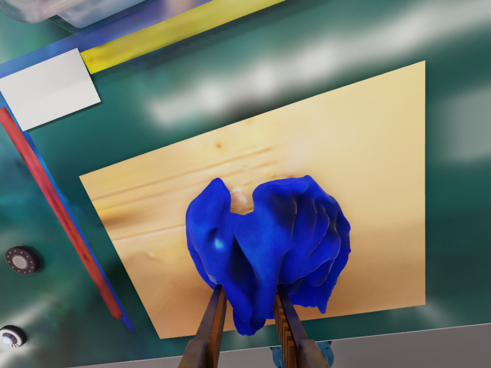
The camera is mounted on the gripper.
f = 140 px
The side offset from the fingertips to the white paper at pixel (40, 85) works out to 8.1 inches left.
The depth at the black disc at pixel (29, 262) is 7.4 inches.
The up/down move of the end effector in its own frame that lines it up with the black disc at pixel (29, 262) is 1.0 inches down.
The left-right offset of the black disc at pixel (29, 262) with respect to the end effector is 11.2 inches left.
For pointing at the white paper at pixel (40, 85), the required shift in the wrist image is up.
